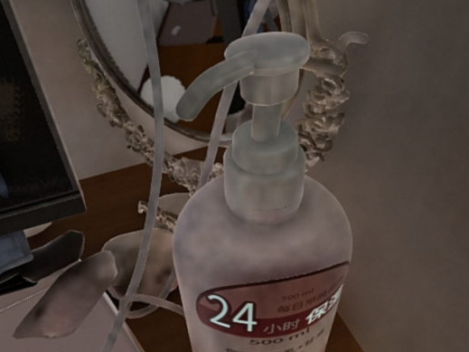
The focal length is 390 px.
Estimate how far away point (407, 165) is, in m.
0.163
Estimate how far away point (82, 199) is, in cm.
19.0
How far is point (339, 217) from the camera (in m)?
0.136
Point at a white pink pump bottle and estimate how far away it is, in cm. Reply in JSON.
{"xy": [288, 280], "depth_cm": 10.7}
